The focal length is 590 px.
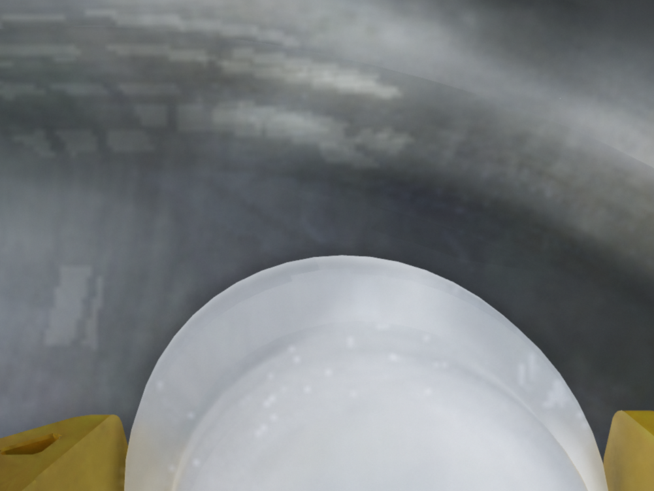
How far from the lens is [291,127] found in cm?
12.3

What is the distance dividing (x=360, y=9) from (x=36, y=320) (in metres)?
0.09

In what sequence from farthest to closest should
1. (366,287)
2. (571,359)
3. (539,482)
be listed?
(571,359) → (366,287) → (539,482)

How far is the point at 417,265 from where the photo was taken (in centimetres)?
12.1

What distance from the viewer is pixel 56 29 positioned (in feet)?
0.39

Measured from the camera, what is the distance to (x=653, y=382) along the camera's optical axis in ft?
0.38

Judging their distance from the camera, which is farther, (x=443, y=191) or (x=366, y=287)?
(x=443, y=191)

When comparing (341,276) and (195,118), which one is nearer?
(341,276)

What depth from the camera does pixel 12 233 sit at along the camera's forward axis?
124 mm

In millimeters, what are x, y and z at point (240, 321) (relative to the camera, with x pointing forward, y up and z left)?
(90, -12, 13)

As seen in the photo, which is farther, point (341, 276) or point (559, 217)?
point (559, 217)

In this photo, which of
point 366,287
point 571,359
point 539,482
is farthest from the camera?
point 571,359

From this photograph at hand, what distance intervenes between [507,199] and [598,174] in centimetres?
1.8

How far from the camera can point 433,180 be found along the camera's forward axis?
0.12m

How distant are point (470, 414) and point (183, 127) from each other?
86 millimetres

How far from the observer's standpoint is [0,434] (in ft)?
0.40

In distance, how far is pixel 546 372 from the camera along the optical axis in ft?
0.29

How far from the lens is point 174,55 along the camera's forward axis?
12.1 centimetres

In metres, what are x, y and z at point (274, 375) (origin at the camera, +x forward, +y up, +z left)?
(0.072, -0.016, 0.006)

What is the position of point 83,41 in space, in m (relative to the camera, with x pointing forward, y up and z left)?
(0.121, 0.041, 0.048)

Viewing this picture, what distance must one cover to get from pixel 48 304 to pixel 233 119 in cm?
5.3

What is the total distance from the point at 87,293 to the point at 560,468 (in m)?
0.10

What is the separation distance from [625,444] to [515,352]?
0.02 meters
